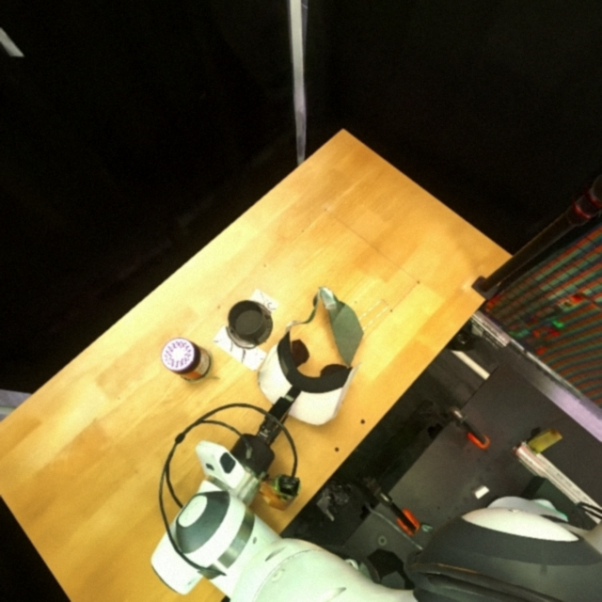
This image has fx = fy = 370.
**Question:** Estimate the distance that separates the vr headset seen at 317,399 and the black holder seen at 243,341.
**Answer:** 23.3 cm or so.

**Question:** Who's farther from the camera here, the vr headset seen at 317,399 or the black holder seen at 243,341?
**Answer:** I think the black holder.

**Question:** What's the z-distance of the spot at 360,463 from the camera?
**Answer:** It's roughly 157.1 cm from the lens.

**Question:** The spot at 94,40 is how far from the camera?
**Answer:** 70.0 cm, roughly.

**Question:** Can you measure the spot at 94,40 to the spot at 51,545?
**Answer:** I get 98.6 cm.

